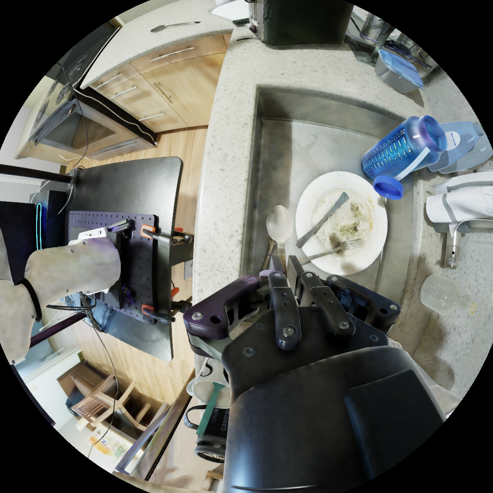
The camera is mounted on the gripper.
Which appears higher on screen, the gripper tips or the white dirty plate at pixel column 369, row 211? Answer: the white dirty plate at pixel column 369, row 211
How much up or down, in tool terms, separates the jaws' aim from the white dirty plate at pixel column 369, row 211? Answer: 20 millimeters up
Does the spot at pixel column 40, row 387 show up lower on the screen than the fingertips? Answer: yes
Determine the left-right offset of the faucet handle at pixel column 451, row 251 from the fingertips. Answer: 392 millimeters right
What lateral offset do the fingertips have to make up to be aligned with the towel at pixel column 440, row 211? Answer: 327 millimeters right
